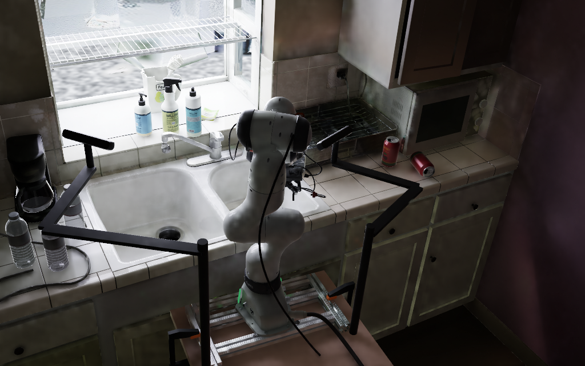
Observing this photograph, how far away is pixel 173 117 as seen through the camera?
97.33 inches

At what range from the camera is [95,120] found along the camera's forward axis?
8.498 feet

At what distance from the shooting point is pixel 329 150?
249.7cm

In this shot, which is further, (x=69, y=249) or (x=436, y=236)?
(x=436, y=236)

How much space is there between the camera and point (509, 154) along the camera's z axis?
8.978ft

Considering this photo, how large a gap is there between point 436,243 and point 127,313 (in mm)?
1368

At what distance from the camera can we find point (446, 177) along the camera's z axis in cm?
255.3

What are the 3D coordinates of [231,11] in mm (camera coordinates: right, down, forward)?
(-279, -779, 2773)

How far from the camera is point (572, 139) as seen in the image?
2.432m

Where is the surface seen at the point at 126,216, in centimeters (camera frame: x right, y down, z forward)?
(-67.8, 13.6, 249.6)

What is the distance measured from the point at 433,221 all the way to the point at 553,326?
2.487 feet

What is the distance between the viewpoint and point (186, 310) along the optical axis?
2068 millimetres

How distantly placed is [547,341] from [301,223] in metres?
1.572

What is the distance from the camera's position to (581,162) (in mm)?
2421

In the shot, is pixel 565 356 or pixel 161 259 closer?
pixel 161 259

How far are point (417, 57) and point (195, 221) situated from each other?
109.8 cm

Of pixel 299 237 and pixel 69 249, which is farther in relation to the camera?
pixel 69 249

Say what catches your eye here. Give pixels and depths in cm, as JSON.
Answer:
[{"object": "cupboard door", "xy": [443, 266], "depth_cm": 284.7}, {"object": "faucet", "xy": [216, 155], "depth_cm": 252.8}, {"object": "drawer", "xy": [460, 201], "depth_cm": 262.8}, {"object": "spray bottle", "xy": [168, 113], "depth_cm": 245.7}]
